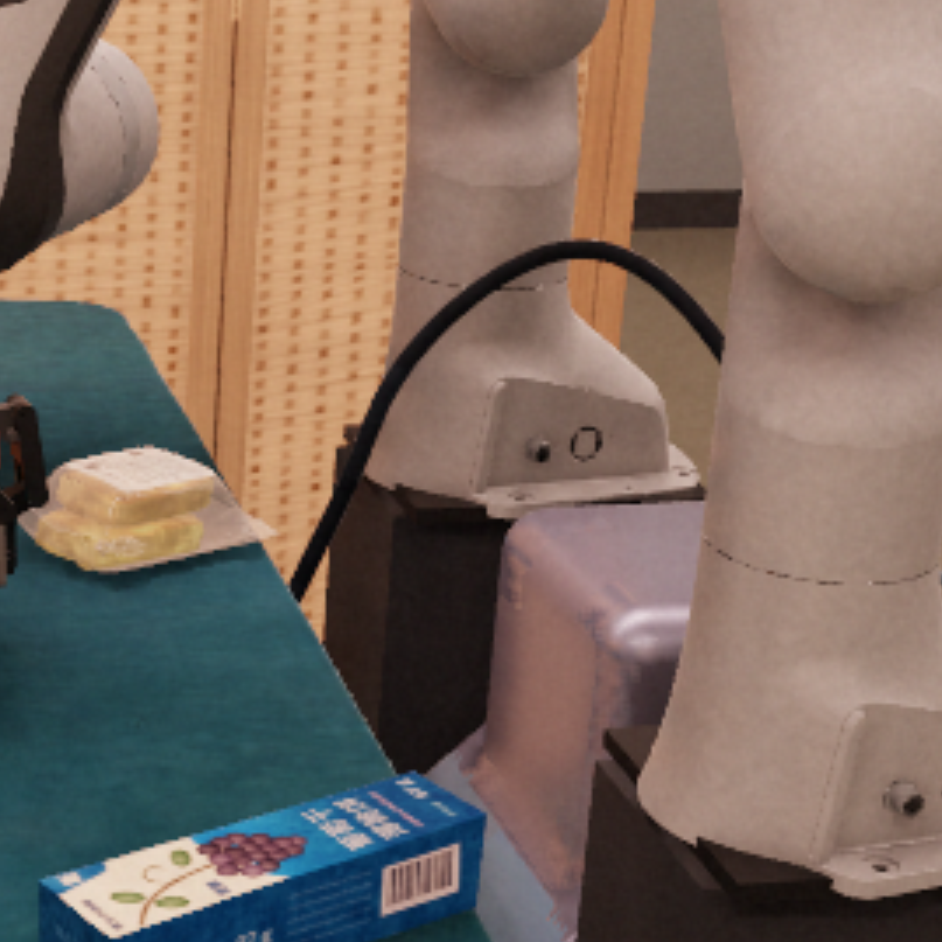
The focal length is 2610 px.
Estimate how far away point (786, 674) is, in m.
1.208
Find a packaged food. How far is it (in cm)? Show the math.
Location: (155, 516)
Opposite edges: (24, 530), (227, 489)
Size in the image = sqrt((227 - 24)^2 + (530 - 489)^2) = 207 px
True size: about 12.6 cm
Depth = focal length * true size / size in the image = 2610 * 12.6 / 207 = 158.9 cm
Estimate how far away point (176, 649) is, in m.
1.456
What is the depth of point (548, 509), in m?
1.605
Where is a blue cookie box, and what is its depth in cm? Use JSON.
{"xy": [393, 852], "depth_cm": 114.6}
